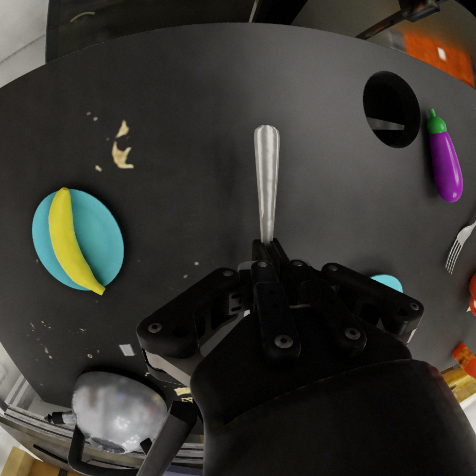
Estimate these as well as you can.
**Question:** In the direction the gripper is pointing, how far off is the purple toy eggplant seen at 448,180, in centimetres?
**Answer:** 1.1 centimetres

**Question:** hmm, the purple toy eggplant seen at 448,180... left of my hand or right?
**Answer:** right

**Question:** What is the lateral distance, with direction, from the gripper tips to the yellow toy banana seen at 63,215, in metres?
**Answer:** 0.157 metres to the left

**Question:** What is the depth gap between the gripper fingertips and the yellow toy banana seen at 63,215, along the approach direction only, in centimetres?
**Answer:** 1.5 centimetres

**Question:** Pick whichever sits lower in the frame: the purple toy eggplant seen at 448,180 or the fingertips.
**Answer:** the fingertips

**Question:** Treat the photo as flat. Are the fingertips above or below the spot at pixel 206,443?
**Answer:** above

